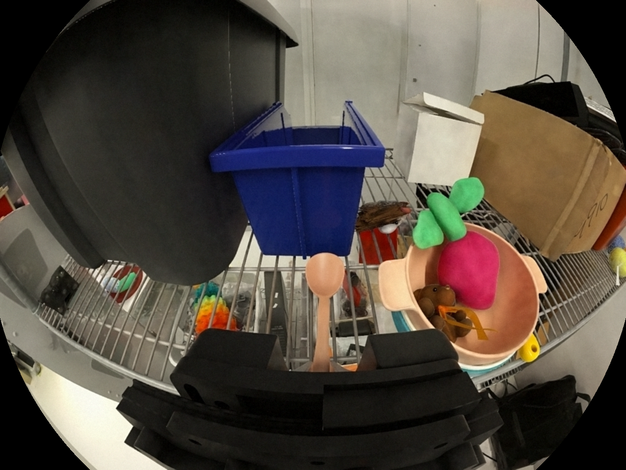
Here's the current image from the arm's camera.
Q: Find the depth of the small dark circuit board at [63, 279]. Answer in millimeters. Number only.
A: 179
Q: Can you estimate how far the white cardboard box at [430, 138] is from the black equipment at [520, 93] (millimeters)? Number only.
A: 242
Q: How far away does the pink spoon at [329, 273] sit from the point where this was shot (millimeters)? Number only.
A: 204
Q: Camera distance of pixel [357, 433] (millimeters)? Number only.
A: 26
